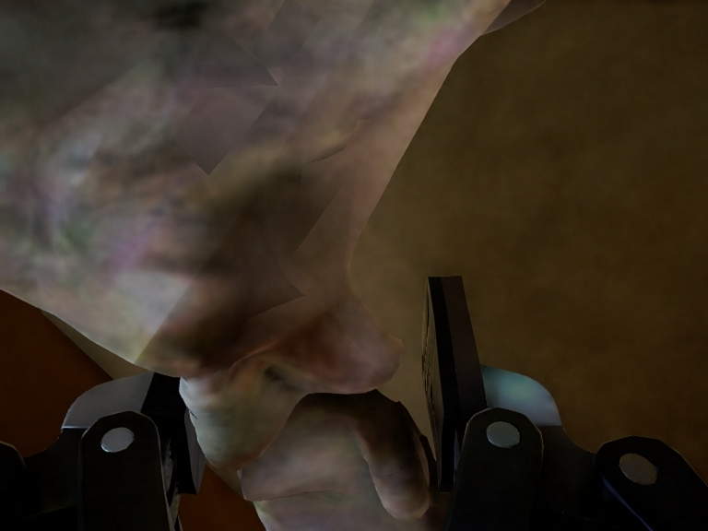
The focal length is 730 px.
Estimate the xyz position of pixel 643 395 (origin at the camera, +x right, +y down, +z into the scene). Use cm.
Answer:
(7.5, 3.4, 18.9)

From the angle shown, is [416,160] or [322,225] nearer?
[322,225]

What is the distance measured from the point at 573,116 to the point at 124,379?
0.113 metres

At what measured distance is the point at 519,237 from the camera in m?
0.181

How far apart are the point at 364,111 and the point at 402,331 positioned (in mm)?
109

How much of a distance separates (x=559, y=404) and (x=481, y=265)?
4.5cm

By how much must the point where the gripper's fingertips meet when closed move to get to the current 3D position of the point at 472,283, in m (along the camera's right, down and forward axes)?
(0.037, -0.003, 0.037)

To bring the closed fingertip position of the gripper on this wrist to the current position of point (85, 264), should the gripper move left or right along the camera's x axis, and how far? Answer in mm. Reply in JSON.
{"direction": "left", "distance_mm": 27}

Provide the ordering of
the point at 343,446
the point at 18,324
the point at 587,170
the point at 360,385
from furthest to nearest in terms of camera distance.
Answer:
1. the point at 18,324
2. the point at 587,170
3. the point at 343,446
4. the point at 360,385

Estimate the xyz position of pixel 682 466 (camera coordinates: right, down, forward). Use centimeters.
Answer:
(4.7, 2.8, 10.4)

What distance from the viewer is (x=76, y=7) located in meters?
0.079

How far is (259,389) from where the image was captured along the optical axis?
11.2cm

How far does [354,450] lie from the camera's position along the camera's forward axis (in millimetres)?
143

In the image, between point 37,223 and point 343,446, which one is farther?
point 343,446

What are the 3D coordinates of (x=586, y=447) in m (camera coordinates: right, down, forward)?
(0.064, 0.050, 0.199)

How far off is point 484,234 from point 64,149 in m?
0.120

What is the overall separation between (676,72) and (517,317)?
0.228 ft

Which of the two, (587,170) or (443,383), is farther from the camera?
(587,170)

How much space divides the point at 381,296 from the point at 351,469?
0.063 m

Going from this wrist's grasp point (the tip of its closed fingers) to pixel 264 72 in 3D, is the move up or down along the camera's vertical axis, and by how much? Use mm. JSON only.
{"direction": "up", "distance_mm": 32}

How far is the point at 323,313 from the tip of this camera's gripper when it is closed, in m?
0.042

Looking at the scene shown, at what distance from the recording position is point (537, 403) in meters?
0.121

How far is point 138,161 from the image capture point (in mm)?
86

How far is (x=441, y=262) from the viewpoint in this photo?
19.0 cm

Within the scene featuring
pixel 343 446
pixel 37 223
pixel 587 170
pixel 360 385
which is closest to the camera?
pixel 37 223

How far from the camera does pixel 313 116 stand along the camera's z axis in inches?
3.77

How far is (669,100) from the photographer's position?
16.0 cm
